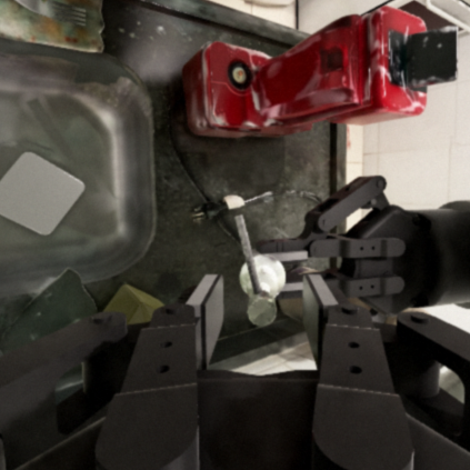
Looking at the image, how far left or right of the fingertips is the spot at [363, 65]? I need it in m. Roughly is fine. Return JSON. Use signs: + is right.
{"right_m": 0.11}
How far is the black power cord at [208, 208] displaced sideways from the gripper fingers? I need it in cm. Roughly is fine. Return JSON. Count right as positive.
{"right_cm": -9}
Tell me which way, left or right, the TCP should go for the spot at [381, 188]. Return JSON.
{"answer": "right"}
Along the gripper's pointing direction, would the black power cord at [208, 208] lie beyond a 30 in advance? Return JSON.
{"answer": false}
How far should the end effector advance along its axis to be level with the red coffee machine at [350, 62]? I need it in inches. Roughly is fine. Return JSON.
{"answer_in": 10}
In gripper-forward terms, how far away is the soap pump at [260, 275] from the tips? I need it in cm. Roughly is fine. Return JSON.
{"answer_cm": 4}
